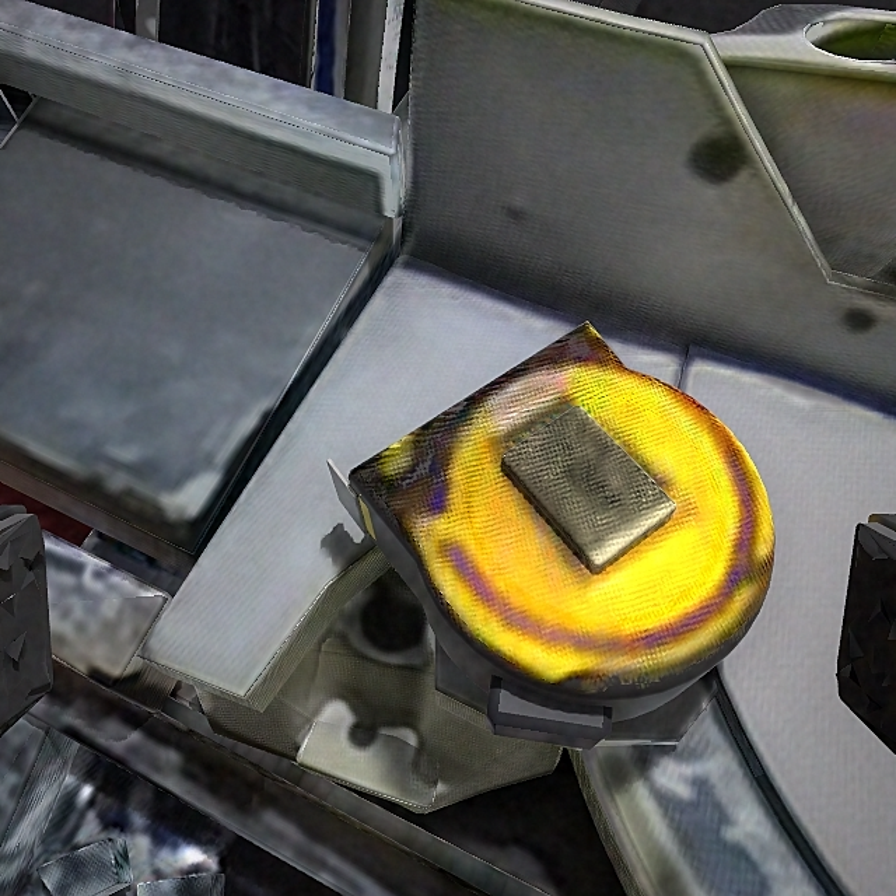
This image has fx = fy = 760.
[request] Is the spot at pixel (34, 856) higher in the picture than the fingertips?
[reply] No.
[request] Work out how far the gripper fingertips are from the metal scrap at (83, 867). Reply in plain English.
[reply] The gap between the jaw tips and the metal scrap at (83, 867) is about 19.9 cm.
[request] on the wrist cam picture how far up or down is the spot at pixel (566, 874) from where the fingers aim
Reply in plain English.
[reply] On the wrist cam picture, the spot at pixel (566, 874) is away from where the fingers aim, vertically, by 11.9 cm down.
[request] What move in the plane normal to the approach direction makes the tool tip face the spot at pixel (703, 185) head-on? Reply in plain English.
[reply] Pointing the fingers straight at the spot at pixel (703, 185) calls for a shift of 5.7 cm right and 6.2 cm up.
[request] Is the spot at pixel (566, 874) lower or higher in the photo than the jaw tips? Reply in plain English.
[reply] The spot at pixel (566, 874) is lower in the photo.
